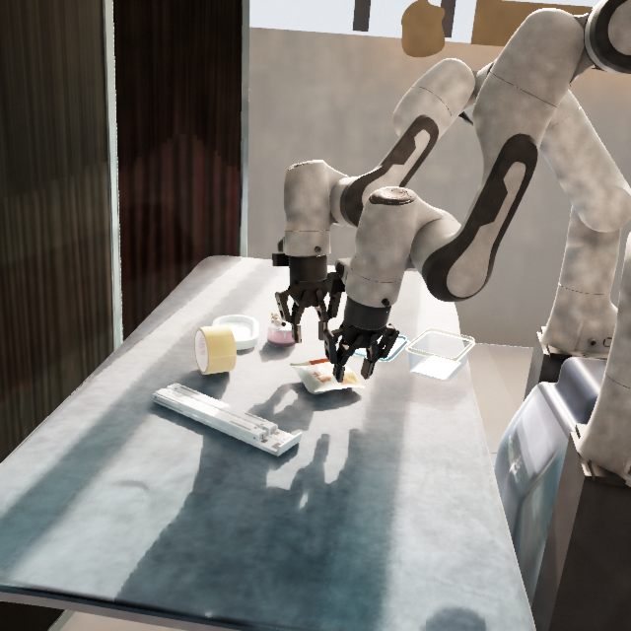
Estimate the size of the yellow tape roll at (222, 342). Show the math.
Physical size ~ 8.7 cm
Opposite edges: (212, 326), (218, 372)
Size in the image = sqrt((218 - 212)**2 + (372 - 326)**2) = 46 px
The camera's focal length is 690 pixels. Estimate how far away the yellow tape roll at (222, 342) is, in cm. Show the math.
Distance from the camera = focal length * physical size / size in the image = 690 * 8.7 / 46 = 130.5 cm
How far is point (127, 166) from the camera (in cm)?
198.7
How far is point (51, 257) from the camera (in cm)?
136.5
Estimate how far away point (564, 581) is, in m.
1.142
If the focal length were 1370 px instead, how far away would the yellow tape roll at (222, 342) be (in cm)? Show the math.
Distance from the camera = focal length * physical size / size in the image = 1370 * 8.7 / 46 = 259.1 cm
